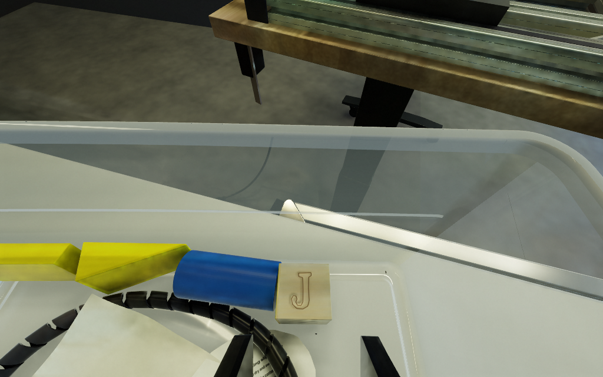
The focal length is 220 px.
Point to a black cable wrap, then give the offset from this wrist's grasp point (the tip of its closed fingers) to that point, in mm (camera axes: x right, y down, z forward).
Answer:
(218, 310), offset (-53, 7, 47)

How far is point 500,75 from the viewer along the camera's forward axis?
0.882 ft

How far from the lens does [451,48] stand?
10.97 inches

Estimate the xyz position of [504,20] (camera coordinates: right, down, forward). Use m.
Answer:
(0.262, -0.216, 0.286)

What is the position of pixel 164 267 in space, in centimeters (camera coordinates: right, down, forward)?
(-9.3, 5.4, 15.0)

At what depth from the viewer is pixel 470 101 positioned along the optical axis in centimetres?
28.6

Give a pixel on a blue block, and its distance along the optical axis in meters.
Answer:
(216,286), 0.127 meters

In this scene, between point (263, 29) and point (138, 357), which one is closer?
point (138, 357)

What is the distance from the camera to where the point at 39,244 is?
0.140m

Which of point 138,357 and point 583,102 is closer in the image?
point 138,357

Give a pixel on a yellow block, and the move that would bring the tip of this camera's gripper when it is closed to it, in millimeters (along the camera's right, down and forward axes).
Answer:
(109, 277), offset (-119, -14, 46)

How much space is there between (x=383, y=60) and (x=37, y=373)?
412 millimetres

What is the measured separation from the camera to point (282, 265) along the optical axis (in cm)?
13.2

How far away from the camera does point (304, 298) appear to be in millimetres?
122

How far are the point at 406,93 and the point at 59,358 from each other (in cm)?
45.4

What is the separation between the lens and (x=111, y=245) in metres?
0.139

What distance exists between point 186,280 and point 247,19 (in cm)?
39.7

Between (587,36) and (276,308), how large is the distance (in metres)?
0.456

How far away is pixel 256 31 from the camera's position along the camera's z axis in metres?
0.346
